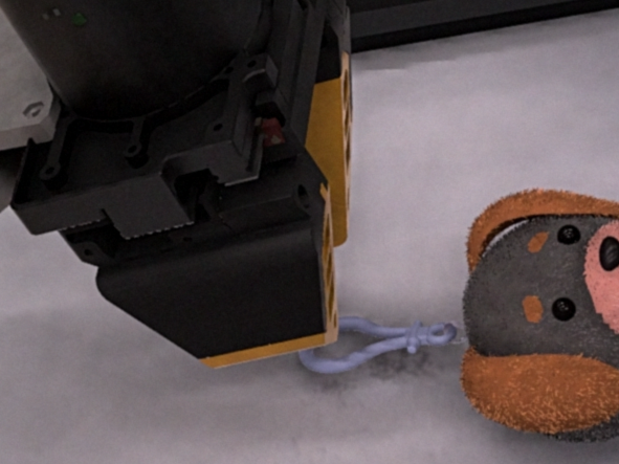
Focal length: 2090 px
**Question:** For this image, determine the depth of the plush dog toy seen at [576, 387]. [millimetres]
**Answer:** 544

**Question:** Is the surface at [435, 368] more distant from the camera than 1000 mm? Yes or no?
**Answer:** No

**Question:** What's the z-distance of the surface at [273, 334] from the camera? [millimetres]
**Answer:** 534

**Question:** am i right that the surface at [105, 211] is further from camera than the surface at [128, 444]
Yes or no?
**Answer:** No

